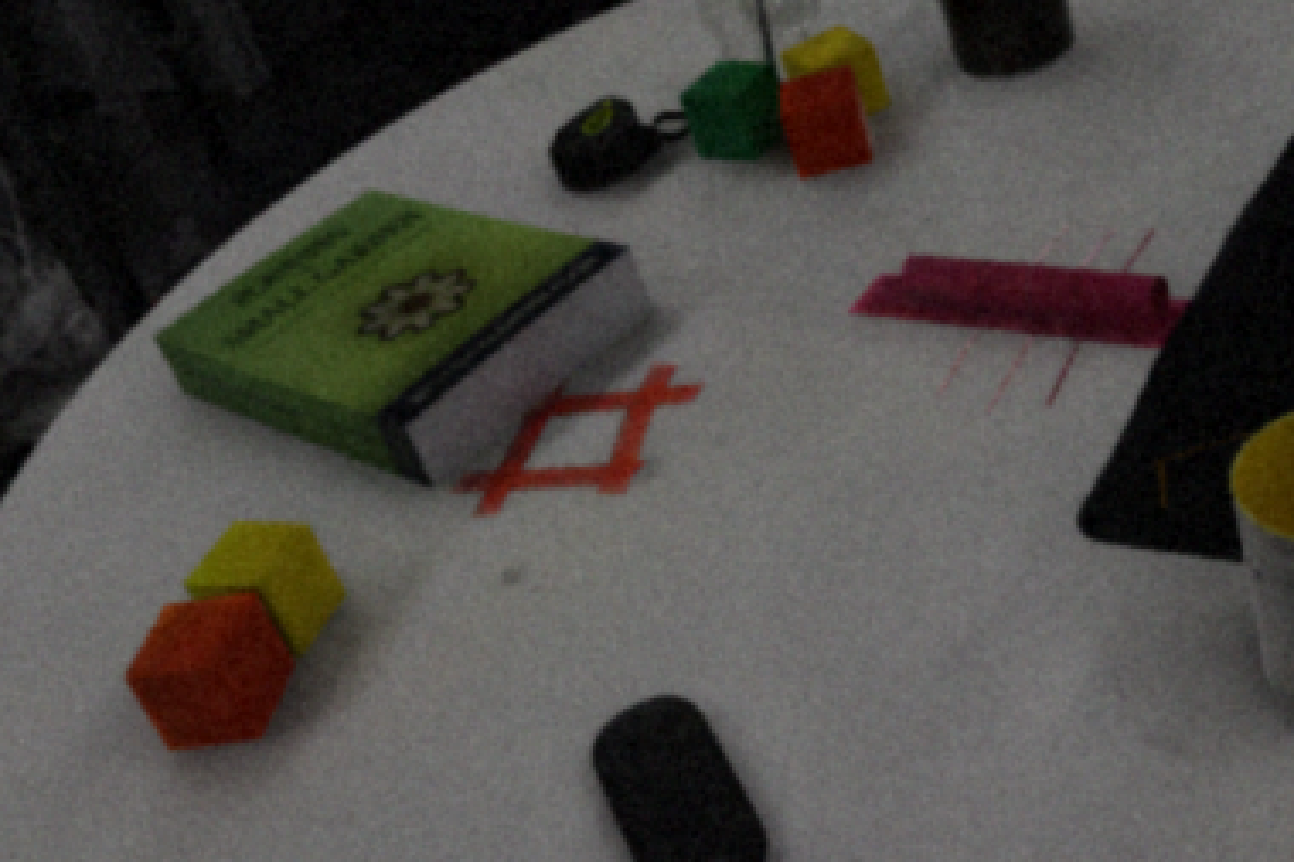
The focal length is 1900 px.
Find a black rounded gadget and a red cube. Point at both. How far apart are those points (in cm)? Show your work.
Black rounded gadget: at (638, 771), depth ≈ 79.2 cm
Red cube: at (236, 686), depth ≈ 87.1 cm
Offset in the image plane ≈ 19.5 cm
Depth offset = 87.1 − 79.2 = 7.9 cm
Straight-line distance = √(offset in the image plane² + depth offset²) = √(19.5² + 7.9²) = 21.0 cm
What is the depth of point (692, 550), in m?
0.93
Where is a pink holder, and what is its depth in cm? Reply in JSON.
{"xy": [961, 284], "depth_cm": 103.1}
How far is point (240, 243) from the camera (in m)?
1.36
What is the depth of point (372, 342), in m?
1.09
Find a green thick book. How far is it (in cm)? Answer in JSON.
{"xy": [393, 352], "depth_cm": 107.7}
